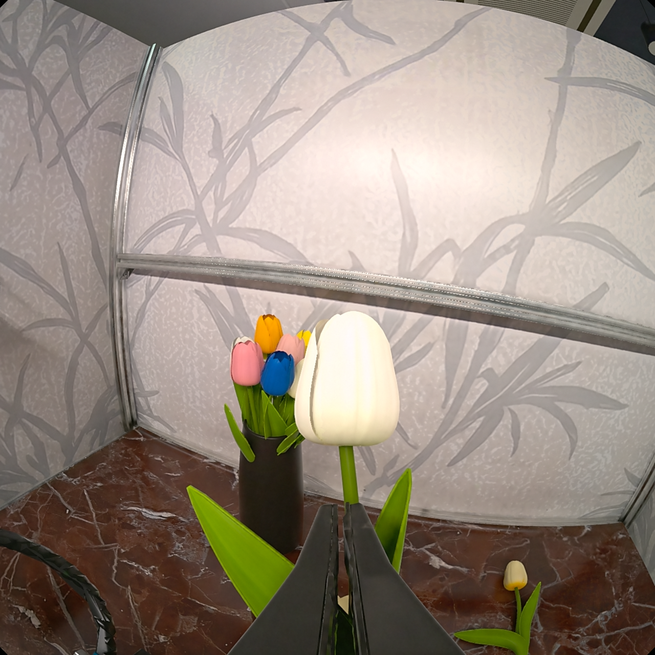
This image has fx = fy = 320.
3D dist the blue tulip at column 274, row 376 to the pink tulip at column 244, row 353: 3.7cm.
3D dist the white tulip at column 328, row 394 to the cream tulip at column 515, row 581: 46.7cm.
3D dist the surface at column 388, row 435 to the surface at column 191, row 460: 60.1cm.
